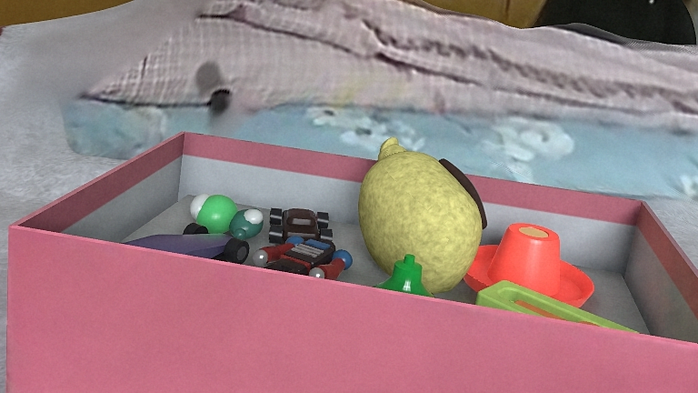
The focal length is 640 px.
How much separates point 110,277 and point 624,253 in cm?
26.7

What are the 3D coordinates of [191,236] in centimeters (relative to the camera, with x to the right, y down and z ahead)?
(-7.3, 1.9, 29.3)

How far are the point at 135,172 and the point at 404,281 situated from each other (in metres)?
0.157

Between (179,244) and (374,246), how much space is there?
3.62 inches

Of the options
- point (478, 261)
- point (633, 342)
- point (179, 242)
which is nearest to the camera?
point (633, 342)

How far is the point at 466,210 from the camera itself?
28.6cm

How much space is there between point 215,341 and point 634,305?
0.680 feet

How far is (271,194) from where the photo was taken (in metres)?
0.381

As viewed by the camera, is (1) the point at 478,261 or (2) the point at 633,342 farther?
(1) the point at 478,261

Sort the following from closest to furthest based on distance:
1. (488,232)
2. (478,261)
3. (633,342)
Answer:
(633,342) → (478,261) → (488,232)

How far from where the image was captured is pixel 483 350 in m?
0.211

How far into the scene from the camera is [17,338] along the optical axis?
0.243 meters

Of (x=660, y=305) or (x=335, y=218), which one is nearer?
(x=660, y=305)

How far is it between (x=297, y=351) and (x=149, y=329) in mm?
55

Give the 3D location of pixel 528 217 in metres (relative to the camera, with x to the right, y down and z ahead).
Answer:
(0.100, 0.012, 0.356)

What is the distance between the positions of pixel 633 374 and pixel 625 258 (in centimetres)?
16.0

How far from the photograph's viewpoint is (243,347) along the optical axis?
0.742 ft

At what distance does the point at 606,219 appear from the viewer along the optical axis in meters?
0.348

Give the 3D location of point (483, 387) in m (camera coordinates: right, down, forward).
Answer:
(0.045, 0.064, 0.215)

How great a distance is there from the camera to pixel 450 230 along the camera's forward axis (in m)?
0.281

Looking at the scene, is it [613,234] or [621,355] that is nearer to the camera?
[621,355]

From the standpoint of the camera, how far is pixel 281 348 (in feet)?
0.734

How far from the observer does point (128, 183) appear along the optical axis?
1.045 ft
